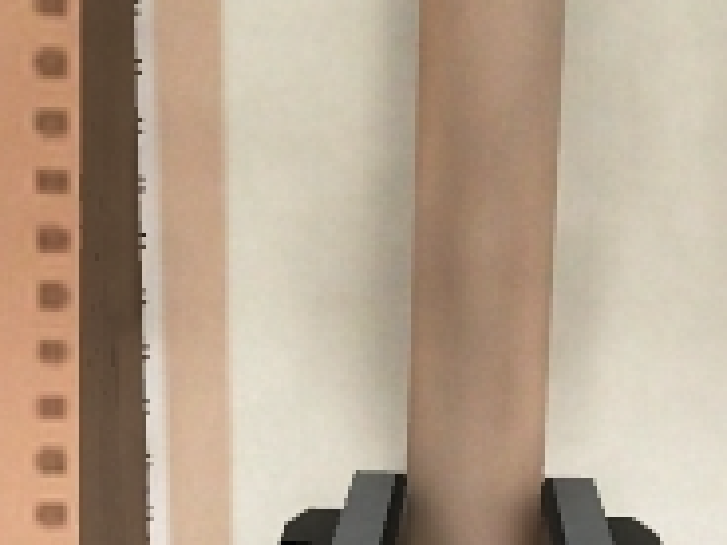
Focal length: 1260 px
Input: If I'm looking through this camera, how far away is the spot at (x=365, y=475)? No need to be exact.
Output: 15 cm
Input: What is the distance between the camera and the spot at (x=314, y=412)? No need to be exact.
Output: 19 cm
Input: Report the point-to-point distance between the spot at (x=606, y=136) and the spot at (x=487, y=286). No need to be exact.
Output: 5 cm
